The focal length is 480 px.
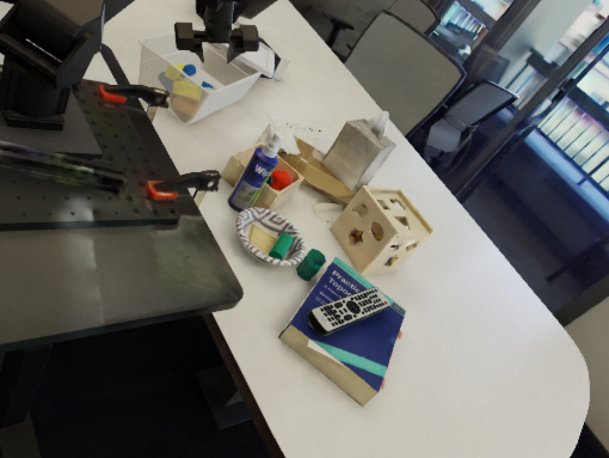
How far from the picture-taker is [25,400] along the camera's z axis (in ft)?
3.45

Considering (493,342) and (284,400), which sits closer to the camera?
(284,400)

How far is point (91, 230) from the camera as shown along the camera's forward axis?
56.7 centimetres

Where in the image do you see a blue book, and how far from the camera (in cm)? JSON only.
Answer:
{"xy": [350, 359], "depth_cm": 78.6}

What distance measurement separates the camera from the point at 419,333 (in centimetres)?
101.5

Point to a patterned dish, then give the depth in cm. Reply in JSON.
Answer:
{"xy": [297, 249], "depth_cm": 95.1}

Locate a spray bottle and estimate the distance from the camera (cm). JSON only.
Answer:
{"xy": [248, 179], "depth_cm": 93.8}

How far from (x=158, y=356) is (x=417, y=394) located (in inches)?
36.75

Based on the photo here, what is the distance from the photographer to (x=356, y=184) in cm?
117.0

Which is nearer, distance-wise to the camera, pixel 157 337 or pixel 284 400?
pixel 284 400

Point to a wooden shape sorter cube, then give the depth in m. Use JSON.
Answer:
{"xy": [368, 201], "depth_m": 1.028}

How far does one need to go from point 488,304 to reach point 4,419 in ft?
3.95

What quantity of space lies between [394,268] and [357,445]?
47.8 cm

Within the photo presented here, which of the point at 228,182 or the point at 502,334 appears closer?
the point at 228,182

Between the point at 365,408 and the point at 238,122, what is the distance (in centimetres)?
79.1

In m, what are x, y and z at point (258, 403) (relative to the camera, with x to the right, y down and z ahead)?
(-0.067, 0.255, 0.692)

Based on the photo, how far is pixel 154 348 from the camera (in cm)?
152.8

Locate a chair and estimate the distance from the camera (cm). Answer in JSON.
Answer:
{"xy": [477, 104], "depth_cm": 267.6}

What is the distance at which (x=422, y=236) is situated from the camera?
1046 mm

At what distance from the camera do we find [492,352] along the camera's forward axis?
3.636 ft

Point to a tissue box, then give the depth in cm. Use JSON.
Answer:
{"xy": [364, 153], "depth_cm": 113.9}

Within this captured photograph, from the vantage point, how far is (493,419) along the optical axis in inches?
37.01

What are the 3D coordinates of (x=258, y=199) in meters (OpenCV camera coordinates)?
(-0.098, -0.064, 1.019)
